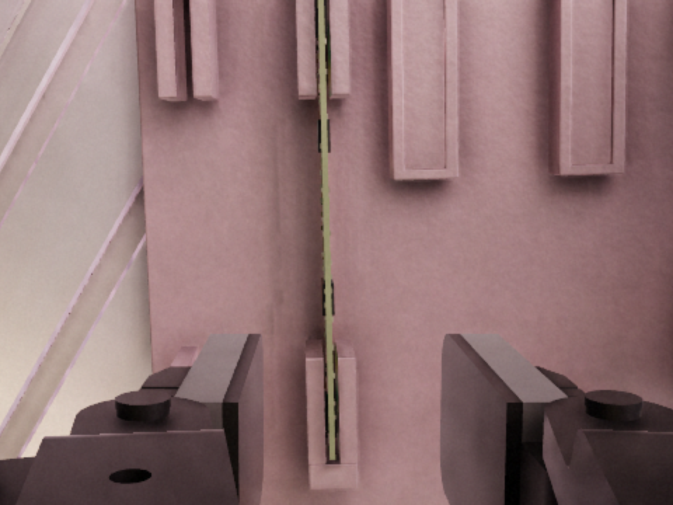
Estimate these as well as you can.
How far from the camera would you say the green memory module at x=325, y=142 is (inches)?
The green memory module at x=325, y=142 sits about 10.2 inches away.
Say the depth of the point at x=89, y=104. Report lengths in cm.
Its depth is about 28.7 centimetres.
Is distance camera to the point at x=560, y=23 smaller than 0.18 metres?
No.
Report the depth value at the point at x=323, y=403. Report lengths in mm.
271 millimetres.
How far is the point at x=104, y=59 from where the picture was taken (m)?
It's about 0.286 metres away.
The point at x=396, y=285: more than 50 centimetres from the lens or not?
No.
